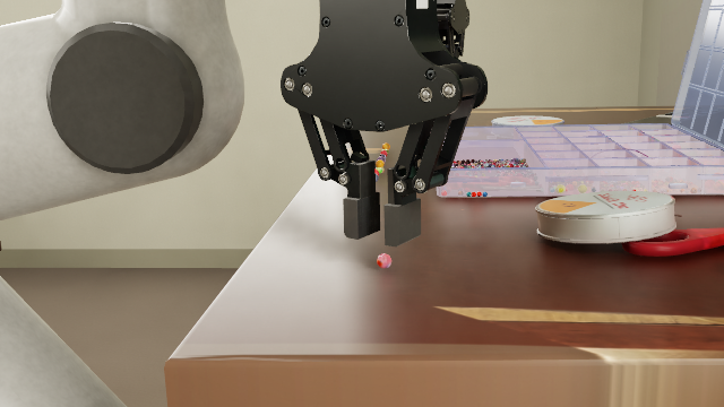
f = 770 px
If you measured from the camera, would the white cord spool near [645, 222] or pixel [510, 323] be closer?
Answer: Pixel [510, 323]
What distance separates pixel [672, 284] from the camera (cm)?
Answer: ~32.2 cm
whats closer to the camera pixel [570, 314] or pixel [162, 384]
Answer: Pixel [570, 314]
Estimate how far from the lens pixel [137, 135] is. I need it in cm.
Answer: ~53.0 cm
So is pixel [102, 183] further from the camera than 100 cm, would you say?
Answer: No
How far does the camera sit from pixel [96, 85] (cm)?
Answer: ~52.4 cm
